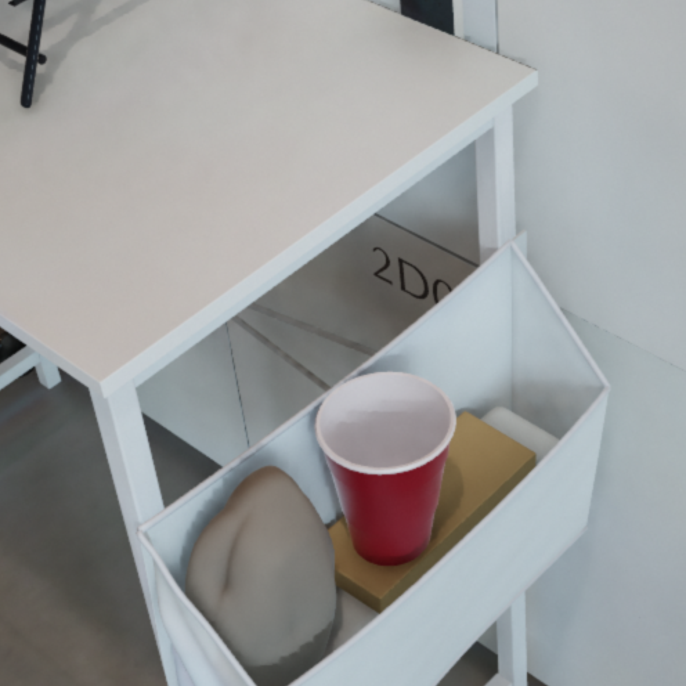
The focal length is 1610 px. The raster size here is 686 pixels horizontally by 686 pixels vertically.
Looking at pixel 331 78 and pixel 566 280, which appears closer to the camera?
pixel 331 78

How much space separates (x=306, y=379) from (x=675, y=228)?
0.579 metres

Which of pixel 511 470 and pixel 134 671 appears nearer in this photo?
pixel 511 470

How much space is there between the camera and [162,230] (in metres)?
1.024

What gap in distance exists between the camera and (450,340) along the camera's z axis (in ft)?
3.952

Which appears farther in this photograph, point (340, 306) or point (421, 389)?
point (340, 306)

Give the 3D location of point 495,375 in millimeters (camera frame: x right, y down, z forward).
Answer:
(121, 26, 1282)

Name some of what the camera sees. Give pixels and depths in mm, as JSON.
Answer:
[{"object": "red cup", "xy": [387, 498], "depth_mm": 1082}]

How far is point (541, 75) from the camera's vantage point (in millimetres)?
1133

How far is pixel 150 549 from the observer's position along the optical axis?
102.2 cm

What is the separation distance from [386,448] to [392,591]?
10.1 cm

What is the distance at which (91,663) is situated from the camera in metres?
1.723

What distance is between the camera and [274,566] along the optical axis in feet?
3.361

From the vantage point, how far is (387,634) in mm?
1110

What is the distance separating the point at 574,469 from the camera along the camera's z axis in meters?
1.244

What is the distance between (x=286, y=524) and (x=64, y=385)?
1068 mm

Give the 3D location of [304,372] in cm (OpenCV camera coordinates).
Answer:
(-3.6, 2.8, 152.3)

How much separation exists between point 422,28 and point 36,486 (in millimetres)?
948
